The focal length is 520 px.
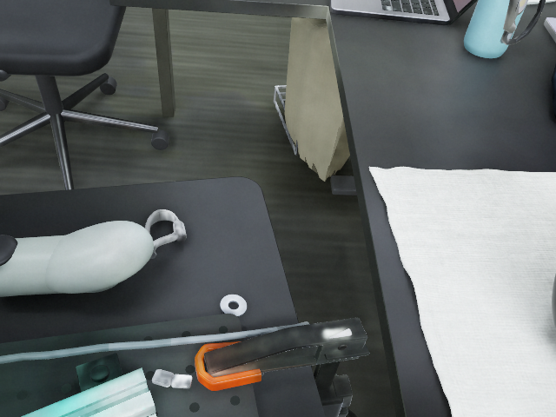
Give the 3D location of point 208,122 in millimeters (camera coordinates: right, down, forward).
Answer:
(-247, -306, 1844)

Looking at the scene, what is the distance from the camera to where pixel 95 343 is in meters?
0.34

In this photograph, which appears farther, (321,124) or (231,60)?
(231,60)

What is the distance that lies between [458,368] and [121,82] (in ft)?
5.91

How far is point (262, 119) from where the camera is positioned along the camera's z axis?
6.167 feet

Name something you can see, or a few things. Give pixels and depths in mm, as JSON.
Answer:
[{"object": "pale grey-green cylinder", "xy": [71, 268], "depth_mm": 341}, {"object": "loose washer", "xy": [232, 298], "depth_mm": 388}]

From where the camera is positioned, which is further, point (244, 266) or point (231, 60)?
point (231, 60)

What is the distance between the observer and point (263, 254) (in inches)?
16.66

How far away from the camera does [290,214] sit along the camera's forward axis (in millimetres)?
1569

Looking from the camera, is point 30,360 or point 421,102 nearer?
point 30,360

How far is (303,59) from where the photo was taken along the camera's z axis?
4.996 feet

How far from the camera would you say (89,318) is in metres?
0.37

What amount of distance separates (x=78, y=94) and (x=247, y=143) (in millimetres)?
570

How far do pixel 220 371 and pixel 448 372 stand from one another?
222mm

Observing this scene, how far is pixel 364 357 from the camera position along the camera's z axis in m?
1.26

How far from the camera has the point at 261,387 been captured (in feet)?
1.13

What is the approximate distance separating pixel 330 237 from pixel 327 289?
7.27 inches

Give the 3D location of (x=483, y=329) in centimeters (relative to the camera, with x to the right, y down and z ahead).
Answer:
(19.0, 11.2, 48.1)
